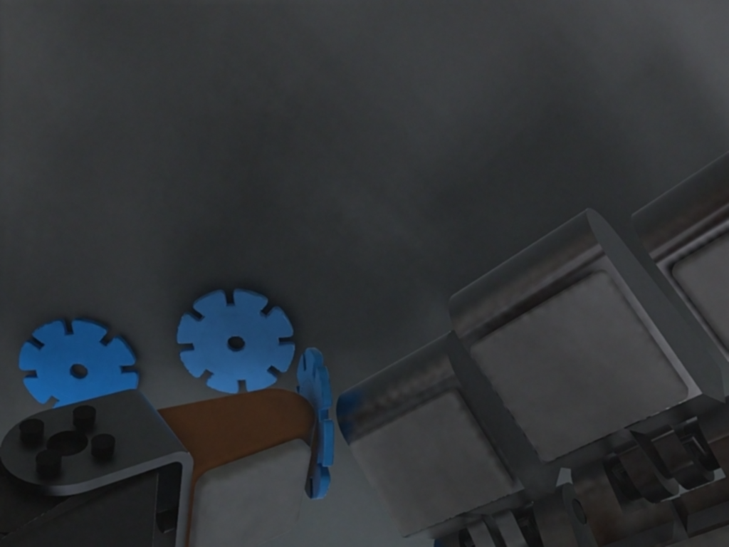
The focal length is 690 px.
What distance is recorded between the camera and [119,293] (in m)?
0.185

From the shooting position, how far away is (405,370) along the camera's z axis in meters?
0.132

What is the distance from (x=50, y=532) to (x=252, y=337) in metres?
0.089

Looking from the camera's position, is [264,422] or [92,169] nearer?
[264,422]

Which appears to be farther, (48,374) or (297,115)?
(48,374)

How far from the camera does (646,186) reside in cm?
17.7

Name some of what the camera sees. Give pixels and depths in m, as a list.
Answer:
- blue snowflake block (233, 318): 0.186 m

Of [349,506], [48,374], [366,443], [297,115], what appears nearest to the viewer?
[366,443]

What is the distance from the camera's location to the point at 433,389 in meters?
0.127

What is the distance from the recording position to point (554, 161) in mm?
174

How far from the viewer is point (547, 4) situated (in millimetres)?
159

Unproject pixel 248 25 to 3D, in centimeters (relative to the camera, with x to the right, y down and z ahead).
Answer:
(-2.7, -5.7, 15.9)

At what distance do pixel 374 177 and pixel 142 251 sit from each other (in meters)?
0.063

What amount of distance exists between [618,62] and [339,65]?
66mm

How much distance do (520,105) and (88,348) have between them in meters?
0.130

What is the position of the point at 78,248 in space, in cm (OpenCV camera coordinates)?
(-7.4, -0.7, 18.0)

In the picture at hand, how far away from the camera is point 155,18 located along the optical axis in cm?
15.8

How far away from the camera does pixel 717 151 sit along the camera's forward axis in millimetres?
174
